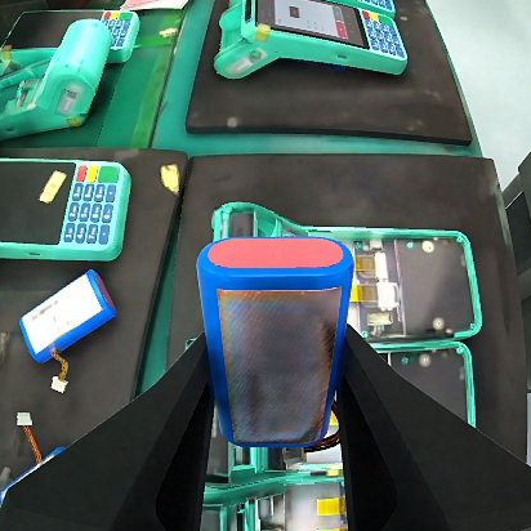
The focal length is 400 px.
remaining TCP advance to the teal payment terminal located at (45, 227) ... 13 cm
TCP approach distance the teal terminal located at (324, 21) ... 28 cm
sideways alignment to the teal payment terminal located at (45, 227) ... 16 cm to the left
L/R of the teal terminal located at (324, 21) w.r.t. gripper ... Right
